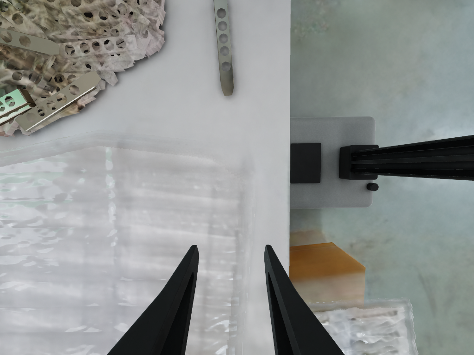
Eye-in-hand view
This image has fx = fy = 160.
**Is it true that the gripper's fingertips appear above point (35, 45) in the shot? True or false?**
false

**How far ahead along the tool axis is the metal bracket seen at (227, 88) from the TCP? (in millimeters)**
174 mm

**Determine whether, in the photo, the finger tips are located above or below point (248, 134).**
below

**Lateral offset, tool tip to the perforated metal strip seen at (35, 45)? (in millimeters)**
236 mm to the left

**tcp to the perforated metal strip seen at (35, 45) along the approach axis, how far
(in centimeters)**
18.8 cm

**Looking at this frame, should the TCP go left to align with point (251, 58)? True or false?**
false

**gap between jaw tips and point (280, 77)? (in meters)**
0.218 m

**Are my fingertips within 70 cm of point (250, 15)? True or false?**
true

